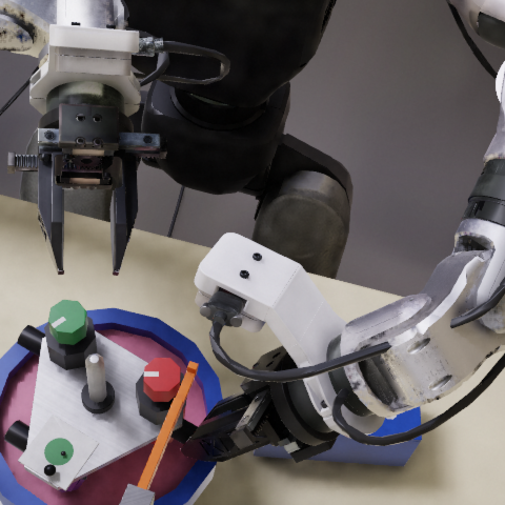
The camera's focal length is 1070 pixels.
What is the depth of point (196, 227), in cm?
181.1
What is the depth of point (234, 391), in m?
0.821
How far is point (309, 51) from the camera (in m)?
0.873
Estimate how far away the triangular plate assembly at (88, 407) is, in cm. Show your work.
Real size ≈ 9.6 cm
Endpoints: (52, 487), (117, 344)
Apparent size = √((117 − 52)² + (487 − 344)²) = 157 px
Depth = focal length × real size / apparent size = 1070 × 9.6 / 157 = 65.4 cm
